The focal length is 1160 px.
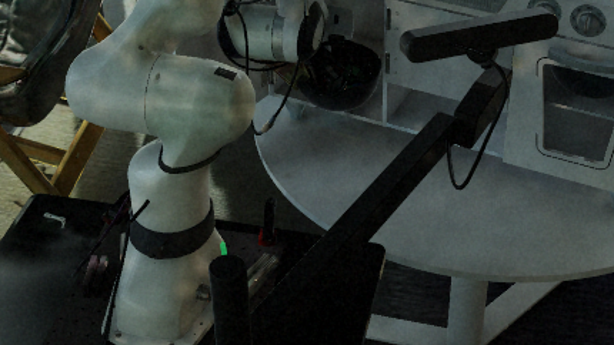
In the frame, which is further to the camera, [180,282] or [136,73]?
[180,282]

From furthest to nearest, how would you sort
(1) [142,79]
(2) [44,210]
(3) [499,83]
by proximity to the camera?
(2) [44,210] → (1) [142,79] → (3) [499,83]

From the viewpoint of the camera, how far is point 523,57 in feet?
6.563

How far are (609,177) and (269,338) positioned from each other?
1.146m

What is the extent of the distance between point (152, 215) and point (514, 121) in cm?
78.7

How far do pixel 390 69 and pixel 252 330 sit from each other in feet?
3.768

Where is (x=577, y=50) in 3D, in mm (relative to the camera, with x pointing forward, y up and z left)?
(1943, 206, -456)

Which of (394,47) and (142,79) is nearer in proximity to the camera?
(142,79)

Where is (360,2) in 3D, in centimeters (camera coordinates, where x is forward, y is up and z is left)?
(244.9, 36.2, -11.4)

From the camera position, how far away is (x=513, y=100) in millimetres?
2062

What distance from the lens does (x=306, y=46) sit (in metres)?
1.990

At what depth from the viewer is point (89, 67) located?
1496 mm

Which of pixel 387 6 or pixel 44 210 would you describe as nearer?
pixel 44 210

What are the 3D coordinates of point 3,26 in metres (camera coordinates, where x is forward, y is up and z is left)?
(3.309, 0.420, 0.870)

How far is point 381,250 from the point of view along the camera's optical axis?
6.057ft

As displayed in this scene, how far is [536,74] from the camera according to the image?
6.590 feet

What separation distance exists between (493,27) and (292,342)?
0.639 m

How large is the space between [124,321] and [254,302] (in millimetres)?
209

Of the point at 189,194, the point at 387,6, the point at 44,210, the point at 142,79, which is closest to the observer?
the point at 142,79

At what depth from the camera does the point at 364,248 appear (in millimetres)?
1849

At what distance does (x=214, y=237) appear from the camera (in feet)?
5.455

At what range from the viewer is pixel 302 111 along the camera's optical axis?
93.37 inches

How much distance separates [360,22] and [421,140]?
1.219m
